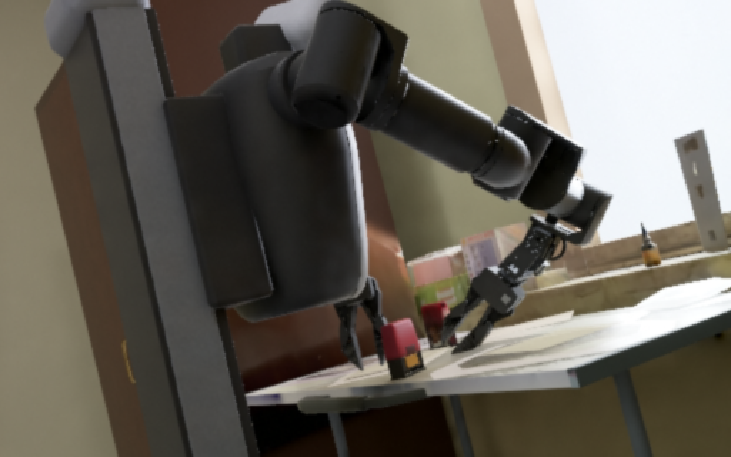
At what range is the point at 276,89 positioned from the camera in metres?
1.037

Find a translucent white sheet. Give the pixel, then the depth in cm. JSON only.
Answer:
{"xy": [664, 302], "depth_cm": 134.7}

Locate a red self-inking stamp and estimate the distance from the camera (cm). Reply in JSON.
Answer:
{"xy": [396, 344], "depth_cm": 128.5}

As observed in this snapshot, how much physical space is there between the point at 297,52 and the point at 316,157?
138 mm

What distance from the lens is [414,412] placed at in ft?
6.685

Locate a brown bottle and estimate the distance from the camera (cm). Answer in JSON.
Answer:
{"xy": [647, 254], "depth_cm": 159.3}

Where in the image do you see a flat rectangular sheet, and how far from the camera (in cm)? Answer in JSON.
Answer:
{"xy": [570, 334], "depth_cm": 120.8}

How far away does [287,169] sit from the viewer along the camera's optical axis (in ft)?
3.451

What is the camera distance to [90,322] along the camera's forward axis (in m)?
2.419

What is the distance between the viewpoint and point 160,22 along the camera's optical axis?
6.172 ft

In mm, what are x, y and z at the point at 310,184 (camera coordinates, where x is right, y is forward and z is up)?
(-72, 1061, 57)

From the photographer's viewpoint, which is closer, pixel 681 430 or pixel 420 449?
pixel 681 430

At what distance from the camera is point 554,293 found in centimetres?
175.0

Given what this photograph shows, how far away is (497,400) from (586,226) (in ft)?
2.464

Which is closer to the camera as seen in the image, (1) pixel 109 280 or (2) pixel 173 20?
(2) pixel 173 20

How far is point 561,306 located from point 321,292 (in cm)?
81.5

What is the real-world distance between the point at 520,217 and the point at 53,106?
135.9 cm

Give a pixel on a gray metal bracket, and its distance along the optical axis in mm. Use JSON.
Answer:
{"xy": [691, 164], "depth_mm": 1547}

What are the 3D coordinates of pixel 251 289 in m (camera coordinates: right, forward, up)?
(-0.147, 1.048, -0.078)

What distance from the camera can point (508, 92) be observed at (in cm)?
199.4

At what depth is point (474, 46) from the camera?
2.071 metres

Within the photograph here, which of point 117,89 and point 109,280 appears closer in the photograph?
point 117,89
